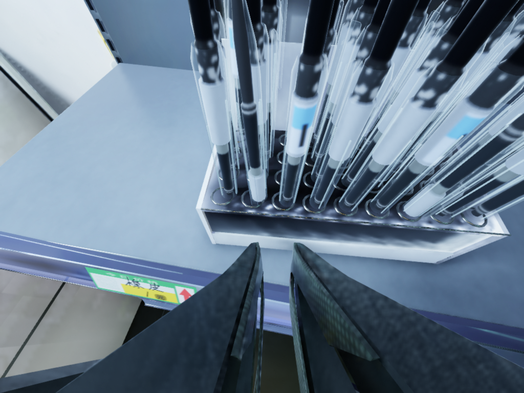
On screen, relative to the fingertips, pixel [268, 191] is higher.
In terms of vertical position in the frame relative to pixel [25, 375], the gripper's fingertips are further up.
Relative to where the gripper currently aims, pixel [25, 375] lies 32 centimetres left and 27 centimetres down.
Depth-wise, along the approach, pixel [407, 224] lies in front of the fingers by 3 centimetres.
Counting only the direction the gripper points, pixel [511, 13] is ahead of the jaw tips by 2 centimetres.
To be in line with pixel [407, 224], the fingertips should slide 8 centimetres right.
